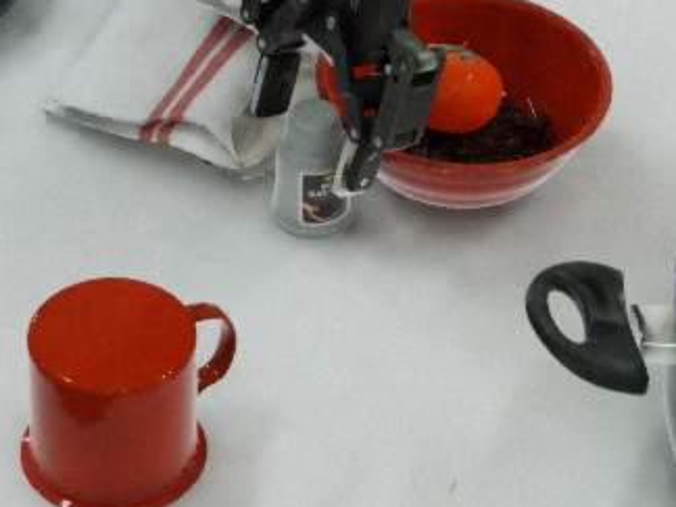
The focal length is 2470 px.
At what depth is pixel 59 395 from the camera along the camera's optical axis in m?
1.141

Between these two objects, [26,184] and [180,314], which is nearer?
[180,314]

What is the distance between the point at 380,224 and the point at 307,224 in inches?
1.72

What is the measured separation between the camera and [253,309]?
50.95 inches

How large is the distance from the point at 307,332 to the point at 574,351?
207mm

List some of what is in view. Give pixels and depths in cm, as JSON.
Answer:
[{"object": "red mug", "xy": [130, 443], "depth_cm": 115.5}, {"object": "grey shaker", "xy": [295, 211], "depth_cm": 132.7}, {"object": "red bowl", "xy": [566, 86], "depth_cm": 139.7}]

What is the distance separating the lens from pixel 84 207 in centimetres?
135.1

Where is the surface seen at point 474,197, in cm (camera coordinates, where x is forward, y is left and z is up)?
(132.9, -7.4, 3.0)

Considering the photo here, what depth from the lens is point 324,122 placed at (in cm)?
130.0

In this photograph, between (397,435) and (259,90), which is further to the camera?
(259,90)

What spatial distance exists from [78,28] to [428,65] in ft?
1.029

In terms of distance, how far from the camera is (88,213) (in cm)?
134.7

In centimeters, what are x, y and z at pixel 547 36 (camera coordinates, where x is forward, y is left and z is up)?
(140.4, -11.9, 12.3)

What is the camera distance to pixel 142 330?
1.161 metres

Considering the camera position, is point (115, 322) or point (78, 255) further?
point (78, 255)

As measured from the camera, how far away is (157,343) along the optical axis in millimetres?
1155

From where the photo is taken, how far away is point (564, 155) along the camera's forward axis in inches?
52.20

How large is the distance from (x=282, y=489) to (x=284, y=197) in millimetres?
193
